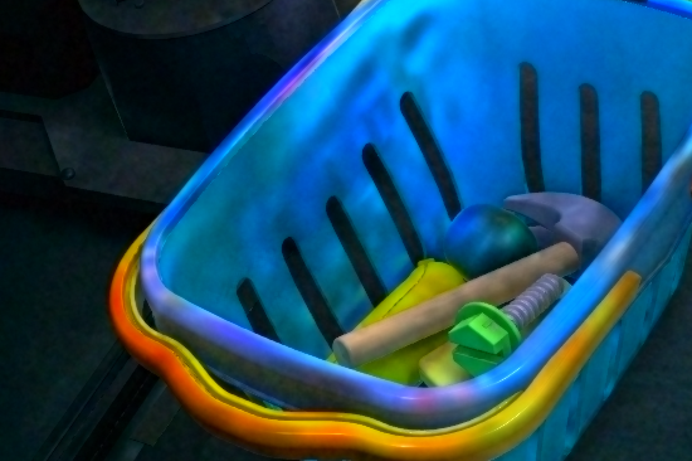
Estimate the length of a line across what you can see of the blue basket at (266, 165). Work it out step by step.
Actual size ≈ 19.0 cm
Opposite edges: (276, 84), (650, 333)
Size in the image = √((650 − 276)² + (333 − 84)²) = 449 px
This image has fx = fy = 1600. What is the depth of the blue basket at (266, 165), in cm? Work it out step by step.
Distance from the camera = focal length × actual size ÷ size in the image = 1600 × 19.0 ÷ 449 = 67.7 cm
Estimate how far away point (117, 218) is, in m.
0.862
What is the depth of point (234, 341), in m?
0.584
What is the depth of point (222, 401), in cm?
57.7
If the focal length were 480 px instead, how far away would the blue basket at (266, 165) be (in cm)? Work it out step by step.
Distance from the camera = focal length × actual size ÷ size in the image = 480 × 19.0 ÷ 449 = 20.3 cm
